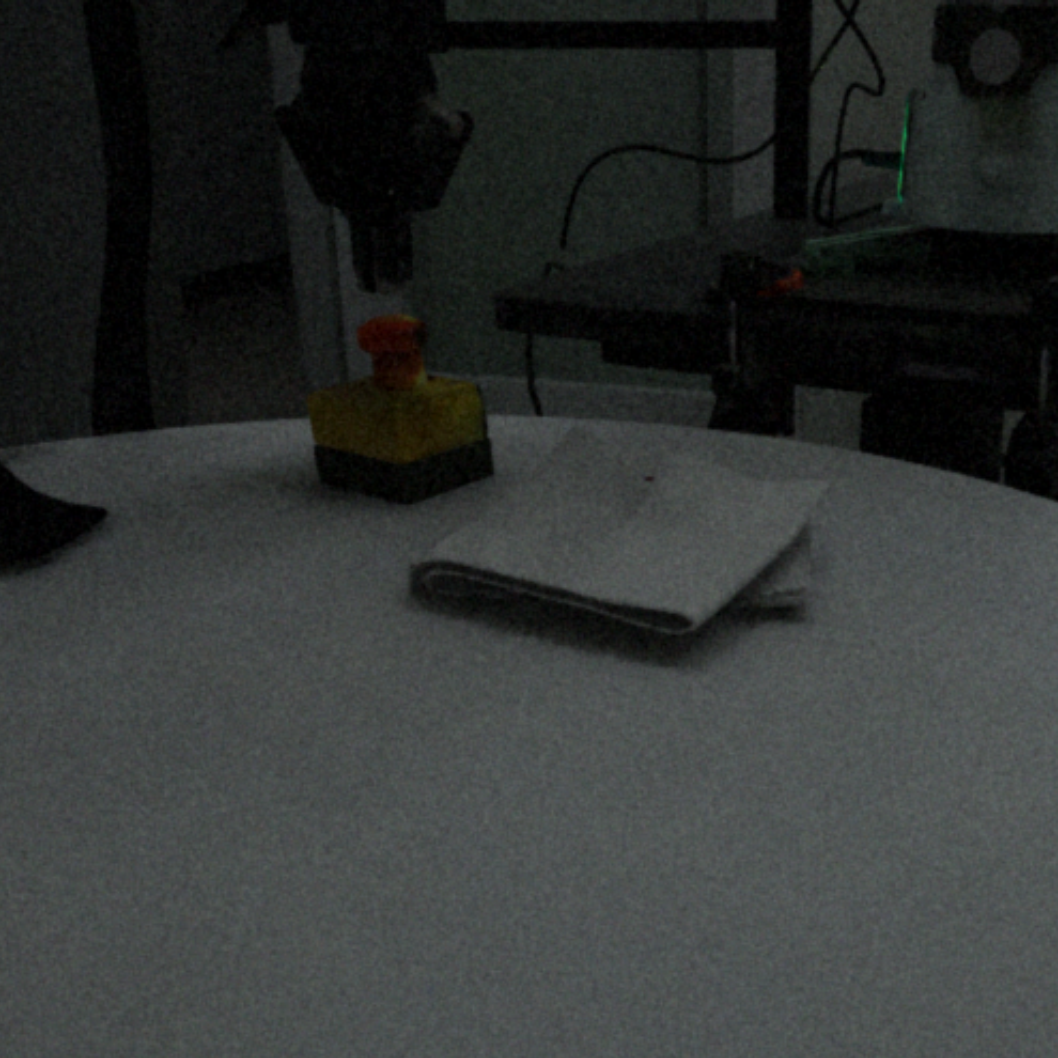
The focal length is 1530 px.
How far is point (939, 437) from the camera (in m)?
1.024
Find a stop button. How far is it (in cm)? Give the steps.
Pixel: (415, 460)
Opposite edges: (380, 316), (411, 504)
Span in the image = sqrt((411 - 380)**2 + (504 - 316)**2) = 191 px
Actual span ~ 10.6 cm
Depth = focal length * actual span / span in the image = 1530 * 10.6 / 191 = 84.9 cm
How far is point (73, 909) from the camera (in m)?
0.465
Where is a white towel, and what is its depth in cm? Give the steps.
Pixel: (734, 543)
Opposite edges: (485, 511), (809, 553)
Span in the image = sqrt((809 - 485)**2 + (553 - 511)**2) = 327 px
Actual span ~ 15.8 cm
Depth = focal length * actual span / span in the image = 1530 * 15.8 / 327 = 73.9 cm
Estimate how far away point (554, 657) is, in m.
0.637
